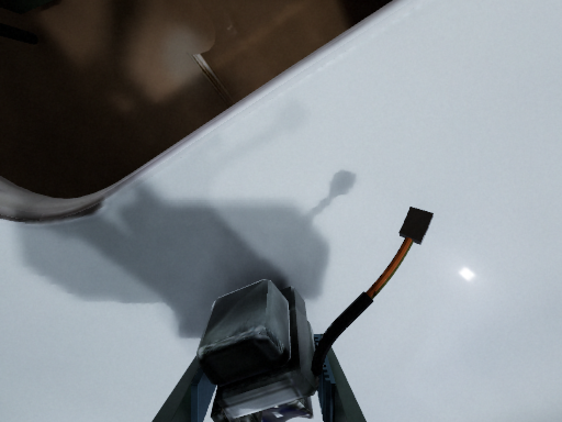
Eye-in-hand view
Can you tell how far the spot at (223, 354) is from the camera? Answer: approximately 4.6 in
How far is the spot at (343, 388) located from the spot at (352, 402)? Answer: approximately 0.3 in
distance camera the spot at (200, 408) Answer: approximately 4.8 in
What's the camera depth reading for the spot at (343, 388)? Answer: approximately 4.5 in
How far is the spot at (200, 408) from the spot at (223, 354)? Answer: approximately 1.1 in
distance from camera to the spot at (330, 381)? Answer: approximately 4.7 in
